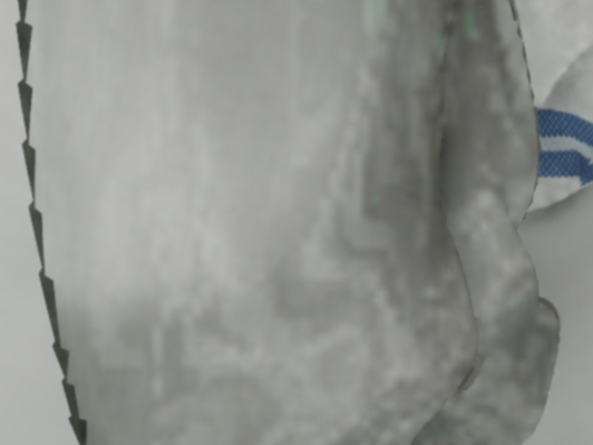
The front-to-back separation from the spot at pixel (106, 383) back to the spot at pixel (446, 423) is 47 mm.
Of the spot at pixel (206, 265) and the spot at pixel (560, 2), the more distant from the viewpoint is the spot at pixel (560, 2).
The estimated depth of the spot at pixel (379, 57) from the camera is 107 mm.
